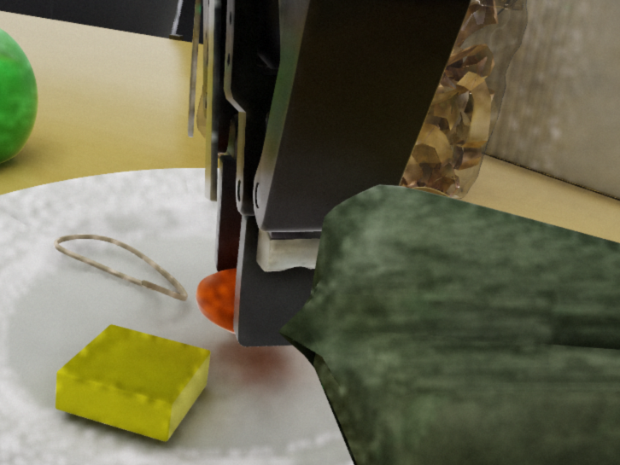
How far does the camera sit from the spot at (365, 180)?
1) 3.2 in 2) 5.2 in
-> 2
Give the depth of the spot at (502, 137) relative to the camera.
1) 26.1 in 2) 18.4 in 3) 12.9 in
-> 2
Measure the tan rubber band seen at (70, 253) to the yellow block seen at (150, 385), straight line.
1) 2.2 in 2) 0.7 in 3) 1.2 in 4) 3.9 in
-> 4
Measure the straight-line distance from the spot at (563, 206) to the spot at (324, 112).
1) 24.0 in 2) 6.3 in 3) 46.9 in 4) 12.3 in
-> 4
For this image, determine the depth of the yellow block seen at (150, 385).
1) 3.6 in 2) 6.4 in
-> 2
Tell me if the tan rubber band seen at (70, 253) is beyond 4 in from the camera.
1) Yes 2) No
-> 1
